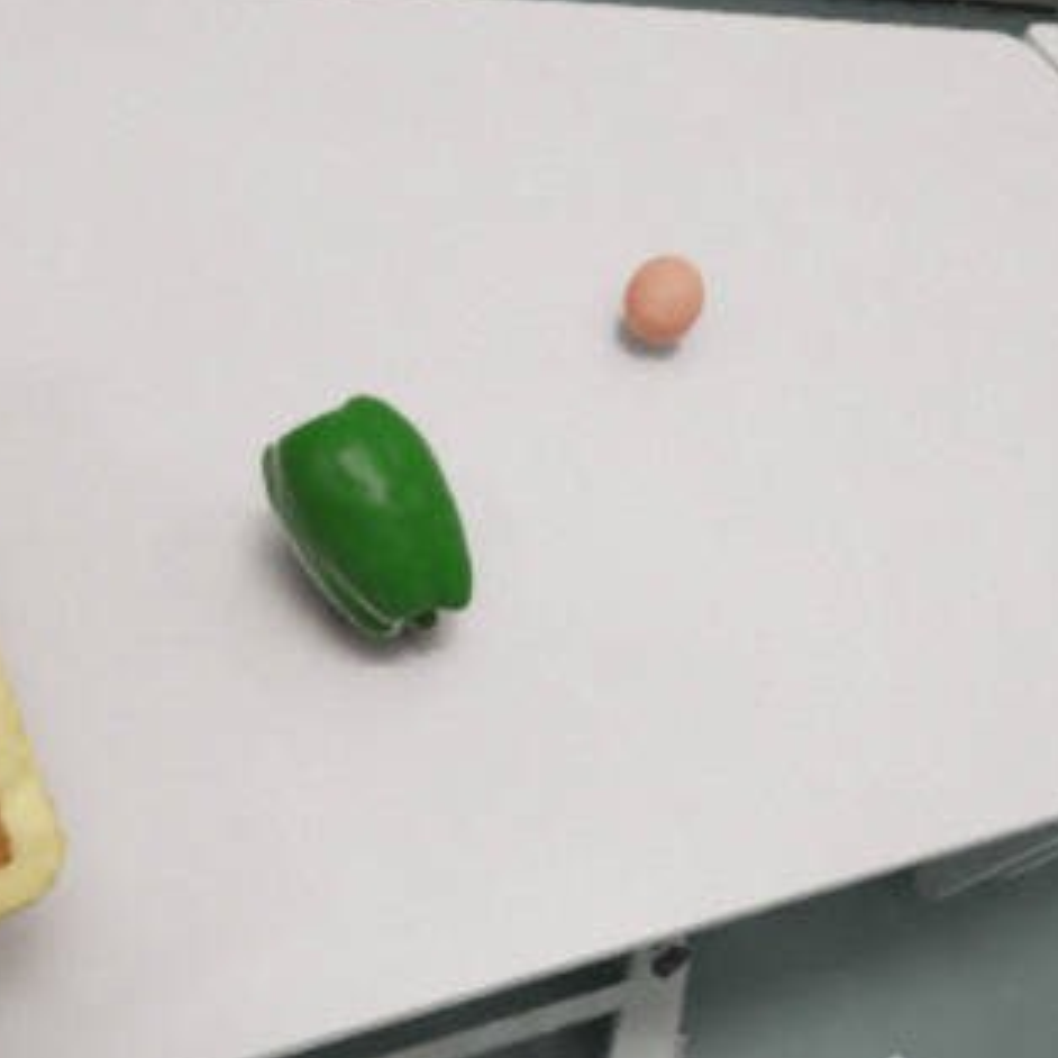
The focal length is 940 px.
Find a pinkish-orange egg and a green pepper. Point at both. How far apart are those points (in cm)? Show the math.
Pinkish-orange egg: pixel (672, 291), depth ≈ 59.2 cm
Green pepper: pixel (341, 470), depth ≈ 40.9 cm
Gap across the image ≈ 22.3 cm
Depth gap = 59.2 - 40.9 = 18.3 cm
Straight-line distance = √(gap across the image² + depth gap²) = √(22.3² + 18.3²) = 28.8 cm
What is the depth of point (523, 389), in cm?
58.7
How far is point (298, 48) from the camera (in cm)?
72.6
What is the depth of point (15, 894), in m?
0.290
